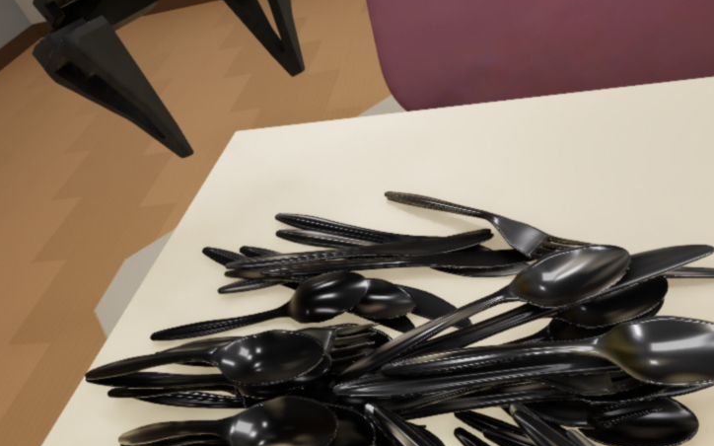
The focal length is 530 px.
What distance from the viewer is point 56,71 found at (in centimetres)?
28.7

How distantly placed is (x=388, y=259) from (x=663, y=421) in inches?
6.54

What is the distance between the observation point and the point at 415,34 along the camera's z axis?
0.776 m

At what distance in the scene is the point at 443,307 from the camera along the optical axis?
288mm

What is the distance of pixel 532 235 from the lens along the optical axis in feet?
0.998

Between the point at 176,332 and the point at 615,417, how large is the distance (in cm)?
25.0

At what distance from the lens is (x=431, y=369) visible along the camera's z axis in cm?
20.9

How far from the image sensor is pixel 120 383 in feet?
0.921

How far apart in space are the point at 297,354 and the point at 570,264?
0.431ft

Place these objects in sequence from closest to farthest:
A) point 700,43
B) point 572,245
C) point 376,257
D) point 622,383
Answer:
point 622,383
point 572,245
point 376,257
point 700,43

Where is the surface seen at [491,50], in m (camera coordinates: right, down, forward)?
(0.200, -0.251, 0.782)

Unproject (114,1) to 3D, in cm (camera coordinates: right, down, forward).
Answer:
(-12.9, -11.8, 30.2)

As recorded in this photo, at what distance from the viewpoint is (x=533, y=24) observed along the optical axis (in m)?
0.760

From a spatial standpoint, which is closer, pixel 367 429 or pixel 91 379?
pixel 367 429

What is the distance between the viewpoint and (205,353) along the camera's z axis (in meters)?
0.250

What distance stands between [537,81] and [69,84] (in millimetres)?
672

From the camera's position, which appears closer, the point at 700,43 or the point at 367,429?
the point at 367,429

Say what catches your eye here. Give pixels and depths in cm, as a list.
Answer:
- black spoon (255, 356): 25.2 cm
- black knife (412, 260): 31.2 cm
